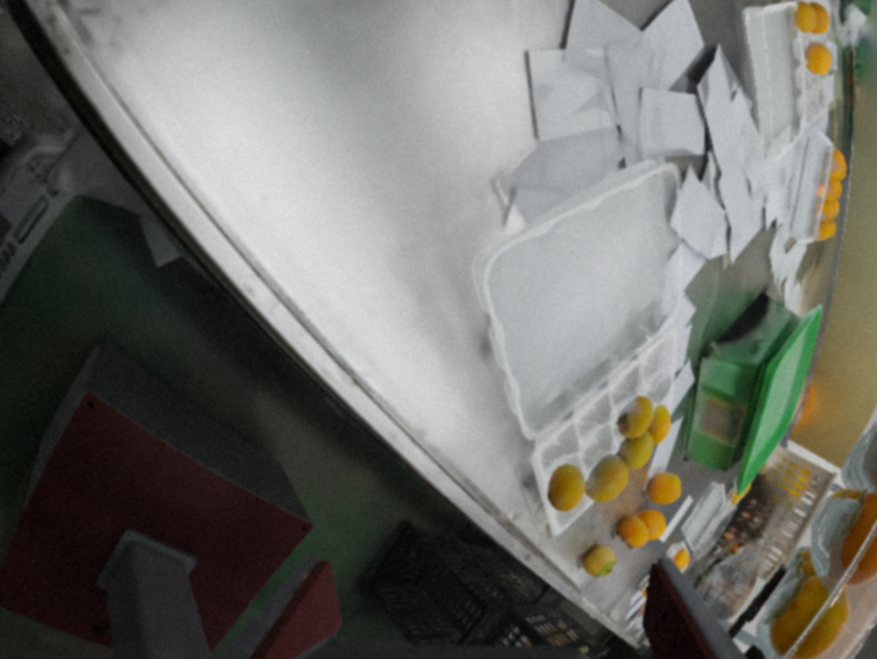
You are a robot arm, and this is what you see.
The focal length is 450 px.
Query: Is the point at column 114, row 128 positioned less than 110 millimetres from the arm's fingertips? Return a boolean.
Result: False
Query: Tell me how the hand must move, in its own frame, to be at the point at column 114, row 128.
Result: 143 millimetres to the left, then 154 millimetres up, then 17 millimetres forward
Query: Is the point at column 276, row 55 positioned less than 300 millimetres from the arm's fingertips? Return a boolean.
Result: True
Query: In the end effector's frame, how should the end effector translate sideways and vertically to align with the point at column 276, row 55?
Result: 98 millimetres to the left, then 199 millimetres up
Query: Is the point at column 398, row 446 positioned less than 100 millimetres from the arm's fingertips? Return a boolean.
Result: False
